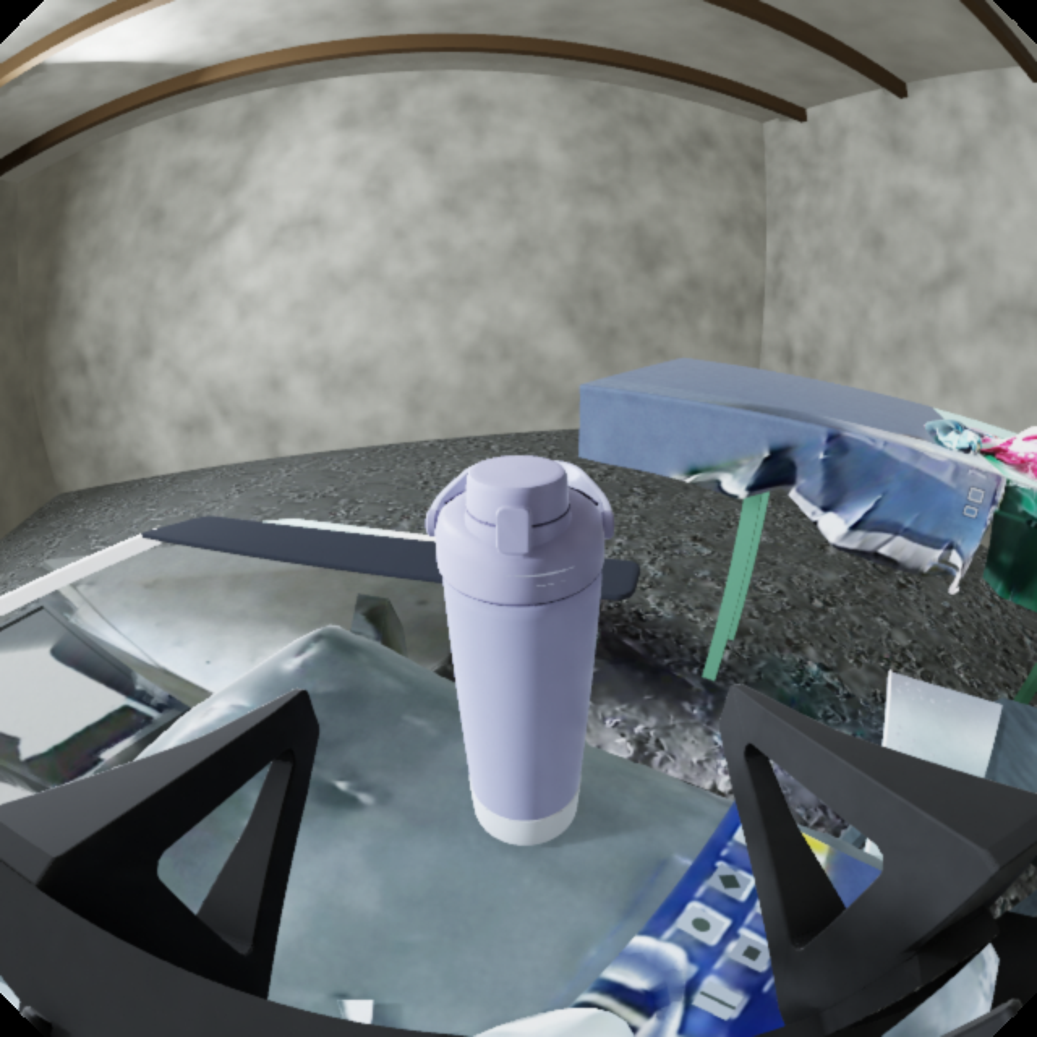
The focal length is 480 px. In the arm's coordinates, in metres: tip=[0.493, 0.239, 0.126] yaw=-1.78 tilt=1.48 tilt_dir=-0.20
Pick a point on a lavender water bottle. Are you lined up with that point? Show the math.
Lavender water bottle: pixel (501, 666)
Going straight down, the gripper lands at: (525, 945)
Error right in the picture ≈ -0.007 m
Error up in the picture ≈ 0.069 m
Picture right, in the arm's axes = (cos(yaw), sin(yaw)) = (cos(-1.78), sin(-1.78)) = (-0.208, -0.978)
Picture up, in the arm's axes = (-sin(yaw), cos(yaw)) = (0.978, -0.208)
Move = error right × picture right + error up × picture up = -0.007 × (-0.208, -0.978) + 0.069 × (0.978, -0.208) = (0.069, -0.008) m
Goal = tip + move = (0.493, 0.239) + (0.069, -0.008) = (0.562, 0.231) m
Length of the move = √(0.069² + (-0.008)²) = 0.069 m
Lined up (within 0.02 m)? 0.069 ≥ 0.02, so no
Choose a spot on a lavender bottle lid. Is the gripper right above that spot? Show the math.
Lavender bottle lid: pixel (525, 509)
Going straight down, the gripper lands at: (525, 945)
Error right in the picture ≈ 0.002 m
Error up in the picture ≈ 0.072 m
Picture right, in the arm's axes = (cos(yaw), sin(yaw)) = (cos(-1.78), sin(-1.78)) = (-0.208, -0.978)
Picture up, in the arm's axes = (-sin(yaw), cos(yaw)) = (0.978, -0.208)
Move = error right × picture right + error up × picture up = 0.002 × (-0.208, -0.978) + 0.072 × (0.978, -0.208) = (0.070, -0.017) m
Goal = tip + move = (0.493, 0.239) + (0.070, -0.017) = (0.563, 0.222) m
Length of the move = √(0.070² + (-0.017)²) = 0.072 m
Lined up (within 0.02 m)? 0.072 ≥ 0.02, so no
